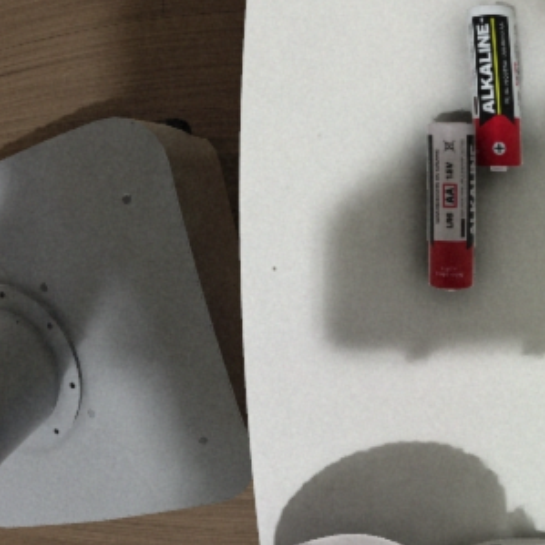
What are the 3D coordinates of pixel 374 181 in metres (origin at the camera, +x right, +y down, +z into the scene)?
(0.030, -0.028, 0.152)

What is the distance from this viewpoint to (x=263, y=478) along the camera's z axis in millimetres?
179

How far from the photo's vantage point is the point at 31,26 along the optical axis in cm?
88.9

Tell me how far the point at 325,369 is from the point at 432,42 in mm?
110

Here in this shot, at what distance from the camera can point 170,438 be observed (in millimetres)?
673

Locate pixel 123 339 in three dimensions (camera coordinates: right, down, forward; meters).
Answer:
(-0.197, 0.081, 0.649)

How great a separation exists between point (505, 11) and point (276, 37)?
0.219 ft

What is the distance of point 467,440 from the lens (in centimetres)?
16.6

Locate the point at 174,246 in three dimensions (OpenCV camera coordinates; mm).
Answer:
(-119, -33, 614)

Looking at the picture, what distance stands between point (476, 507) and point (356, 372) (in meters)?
0.08

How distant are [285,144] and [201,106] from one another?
79.1cm

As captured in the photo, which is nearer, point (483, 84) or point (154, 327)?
point (483, 84)

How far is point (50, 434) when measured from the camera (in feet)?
2.25

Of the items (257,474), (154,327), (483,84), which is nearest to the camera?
(483,84)

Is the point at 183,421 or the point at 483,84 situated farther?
the point at 183,421

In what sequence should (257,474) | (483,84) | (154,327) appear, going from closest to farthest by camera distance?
(483,84)
(257,474)
(154,327)

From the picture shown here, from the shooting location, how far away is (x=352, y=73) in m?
0.15

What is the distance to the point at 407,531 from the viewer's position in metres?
0.18

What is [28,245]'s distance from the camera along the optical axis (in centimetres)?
63.8

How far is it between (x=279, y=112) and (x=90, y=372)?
0.60 metres

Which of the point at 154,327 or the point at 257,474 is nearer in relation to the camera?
the point at 257,474

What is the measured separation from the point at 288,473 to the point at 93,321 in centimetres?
53.0

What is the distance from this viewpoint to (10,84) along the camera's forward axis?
0.92 metres
